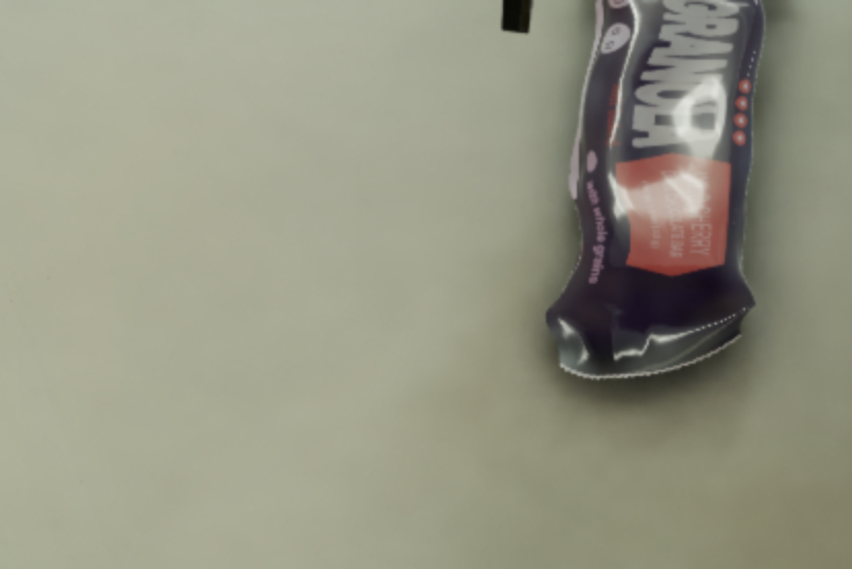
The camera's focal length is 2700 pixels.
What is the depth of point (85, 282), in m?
0.693
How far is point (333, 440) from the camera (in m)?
0.663
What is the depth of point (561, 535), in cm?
64.5
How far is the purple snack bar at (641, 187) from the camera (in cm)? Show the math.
True size ≈ 4.6 cm
Endpoints: (568, 185), (747, 192)
Size in pixels = √((747 - 568)² + (192 - 185)²) = 179 px
Depth = focal length × true size / size in pixels = 2700 × 4.6 / 179 = 69.4 cm
